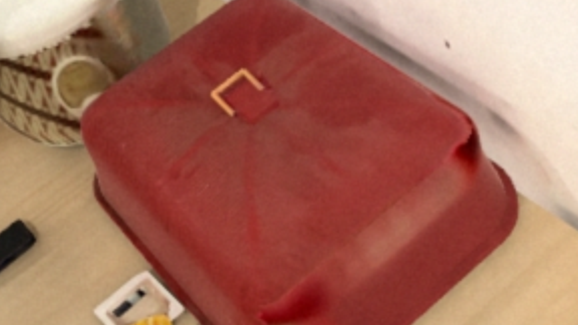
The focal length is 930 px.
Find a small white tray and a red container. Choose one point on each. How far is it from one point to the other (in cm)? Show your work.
Small white tray: pixel (151, 323), depth ≈ 96.0 cm
Red container: pixel (247, 125), depth ≈ 95.5 cm
Difference in the image plane ≈ 22.7 cm
Depth difference = 96.0 − 95.5 = 0.5 cm
Straight-line distance = √(difference in the image plane² + depth difference²) = √(22.7² + 0.5²) = 22.7 cm
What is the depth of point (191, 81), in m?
1.026
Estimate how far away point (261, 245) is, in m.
0.849
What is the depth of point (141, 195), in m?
0.968
